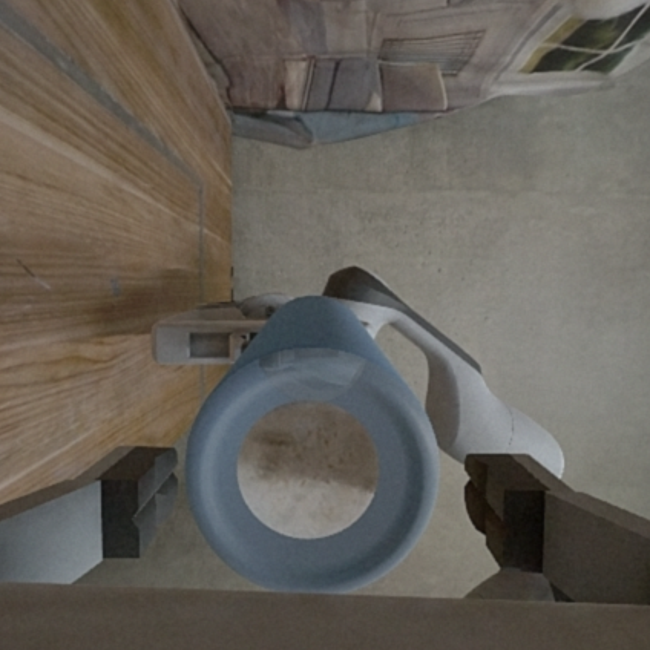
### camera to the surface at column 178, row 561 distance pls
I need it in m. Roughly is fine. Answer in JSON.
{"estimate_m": 0.92}

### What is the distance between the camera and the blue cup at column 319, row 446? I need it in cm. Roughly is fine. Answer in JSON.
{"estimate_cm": 8}

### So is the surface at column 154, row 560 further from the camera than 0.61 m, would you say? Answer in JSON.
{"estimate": true}

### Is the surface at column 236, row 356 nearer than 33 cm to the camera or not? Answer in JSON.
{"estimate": true}

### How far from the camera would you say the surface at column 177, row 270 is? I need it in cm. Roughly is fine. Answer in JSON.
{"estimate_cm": 50}

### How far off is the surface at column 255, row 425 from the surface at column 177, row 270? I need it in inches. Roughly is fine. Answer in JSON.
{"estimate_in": 20}

